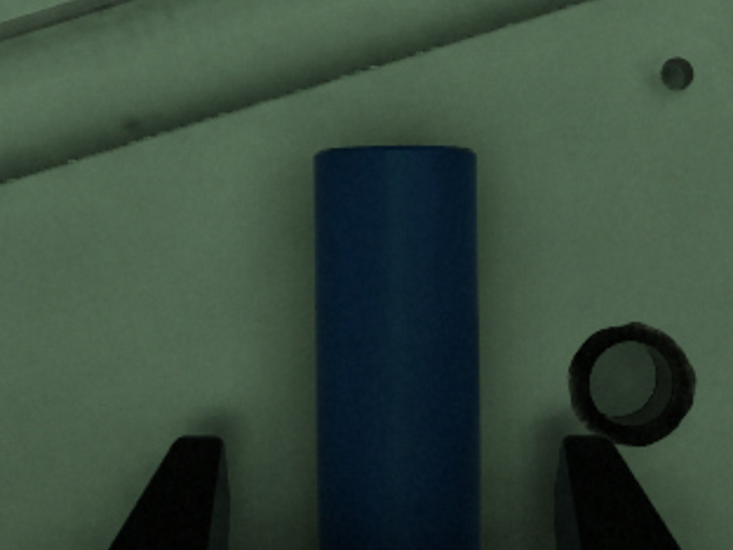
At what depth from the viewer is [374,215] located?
13.4 cm

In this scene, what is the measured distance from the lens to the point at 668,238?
15.0cm

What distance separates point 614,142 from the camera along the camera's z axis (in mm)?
149

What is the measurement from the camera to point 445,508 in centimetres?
13.5

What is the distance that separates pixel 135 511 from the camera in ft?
0.392

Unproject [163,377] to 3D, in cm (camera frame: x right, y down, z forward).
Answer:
(-2.1, 1.0, 15.0)

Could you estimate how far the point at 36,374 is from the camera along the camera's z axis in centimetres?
15.0

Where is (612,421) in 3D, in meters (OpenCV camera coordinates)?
(0.025, 0.015, 0.150)

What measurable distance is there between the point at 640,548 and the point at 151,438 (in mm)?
56

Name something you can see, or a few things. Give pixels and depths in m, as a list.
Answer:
- blue peg [367,417]: 0.135 m

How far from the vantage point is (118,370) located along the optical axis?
150 millimetres

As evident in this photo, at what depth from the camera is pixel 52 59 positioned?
158 millimetres
